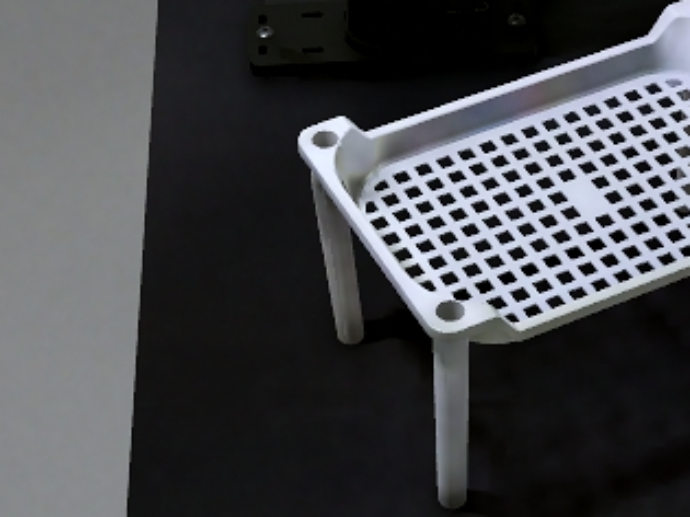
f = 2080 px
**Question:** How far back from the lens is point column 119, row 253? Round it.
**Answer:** ~2.4 meters.

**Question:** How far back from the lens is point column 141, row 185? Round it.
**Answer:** ~2.4 meters.

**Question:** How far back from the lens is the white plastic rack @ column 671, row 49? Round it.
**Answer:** ~1.2 meters.

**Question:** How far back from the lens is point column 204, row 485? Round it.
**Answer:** ~1.2 meters.

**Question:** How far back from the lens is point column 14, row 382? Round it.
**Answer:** ~2.2 meters.

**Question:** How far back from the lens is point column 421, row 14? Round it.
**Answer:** ~1.4 meters.

